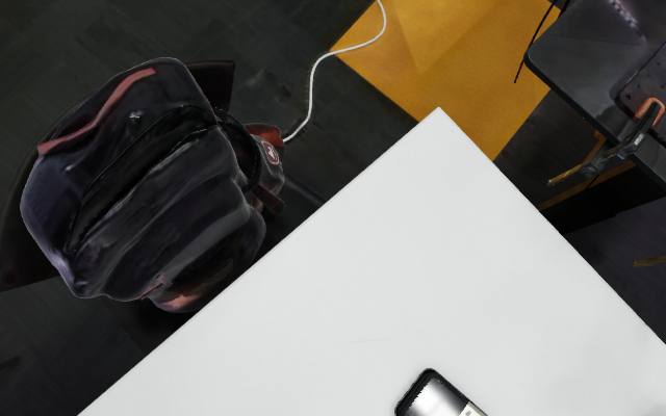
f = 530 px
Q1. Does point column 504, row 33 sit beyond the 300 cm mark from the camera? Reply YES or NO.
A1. NO

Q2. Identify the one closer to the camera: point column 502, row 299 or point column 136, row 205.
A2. I'd say point column 136, row 205.

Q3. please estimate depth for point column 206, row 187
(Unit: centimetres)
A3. I'd say 68.4 cm.

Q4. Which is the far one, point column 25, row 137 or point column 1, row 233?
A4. Farther: point column 25, row 137

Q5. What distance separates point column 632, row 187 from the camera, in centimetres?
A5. It's about 96.4 cm away.

